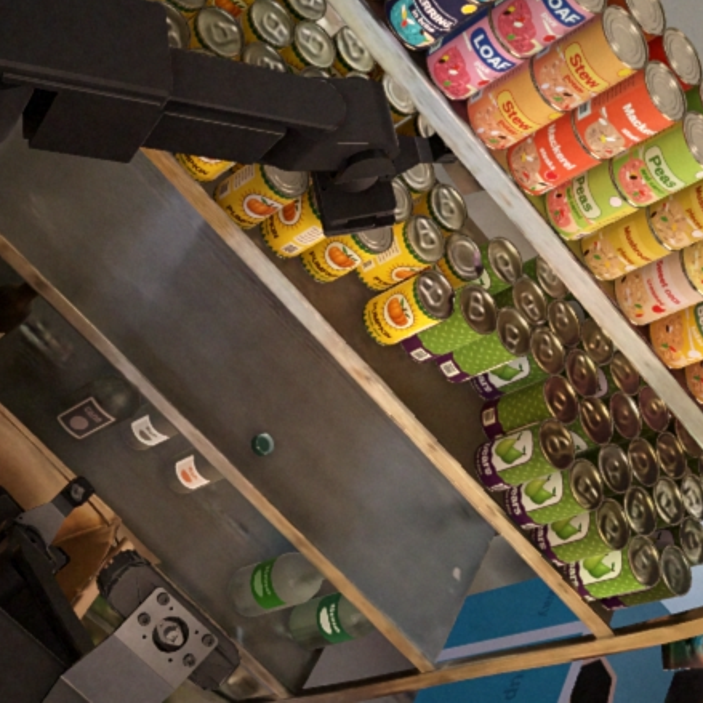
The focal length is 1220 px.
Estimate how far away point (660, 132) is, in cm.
98.0
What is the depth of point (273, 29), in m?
1.216
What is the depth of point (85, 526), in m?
1.451
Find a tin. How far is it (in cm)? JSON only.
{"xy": [609, 114], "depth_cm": 96.7}
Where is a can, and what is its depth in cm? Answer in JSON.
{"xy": [646, 461], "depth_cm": 138.9}
